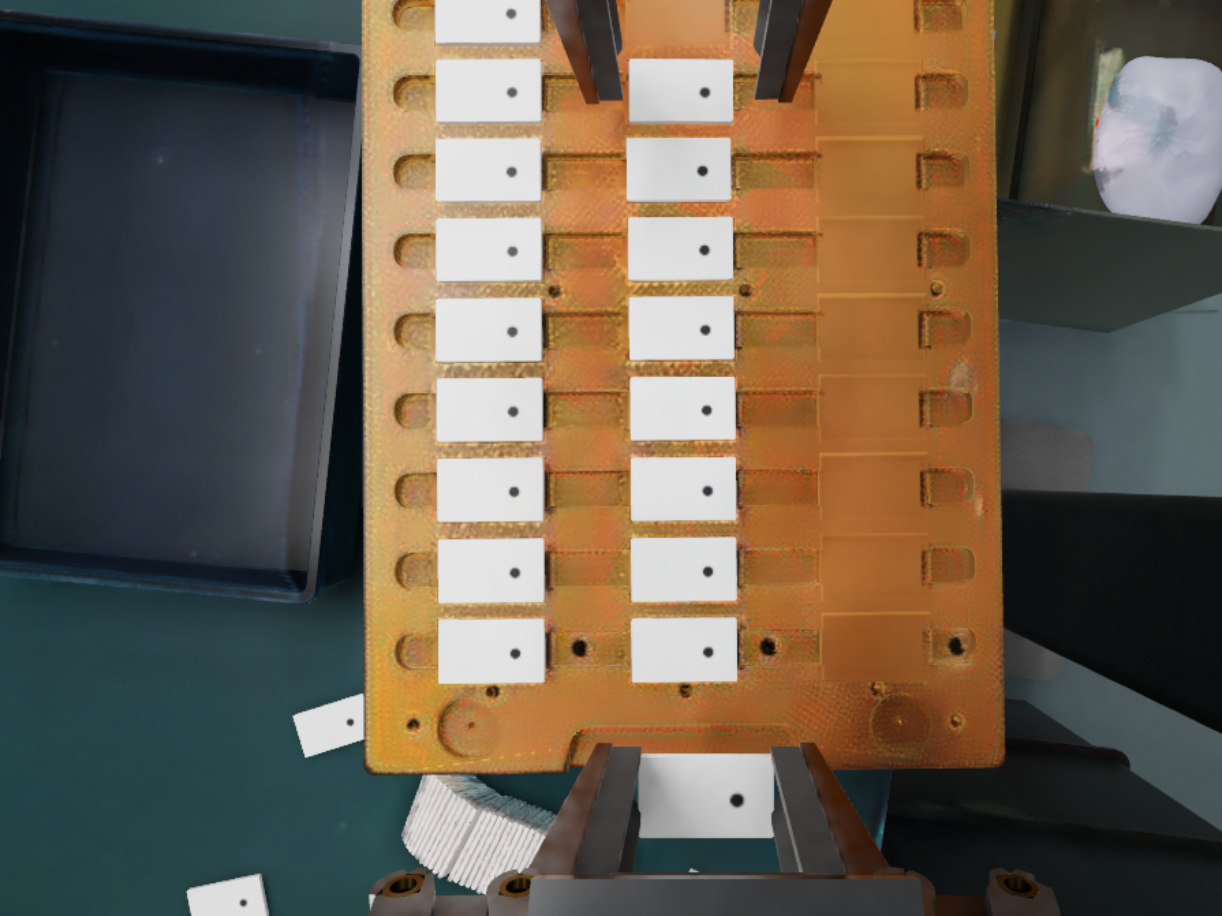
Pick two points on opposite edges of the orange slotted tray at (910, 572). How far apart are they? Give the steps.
Real size ≈ 21.4 cm
Edges: (363, 360), (999, 358)
Apparent size = sqrt((999 - 363)^2 + (360 - 358)^2) = 636 px
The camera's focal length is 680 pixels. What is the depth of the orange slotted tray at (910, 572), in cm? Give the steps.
Depth = focal length * real size / apparent size = 680 * 21.4 / 636 = 22.9 cm
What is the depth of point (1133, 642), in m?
0.536
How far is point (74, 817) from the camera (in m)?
0.329
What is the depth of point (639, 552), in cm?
22.7
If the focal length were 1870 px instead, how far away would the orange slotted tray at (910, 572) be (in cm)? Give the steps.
Depth = focal length * real size / apparent size = 1870 * 21.4 / 636 = 62.9 cm
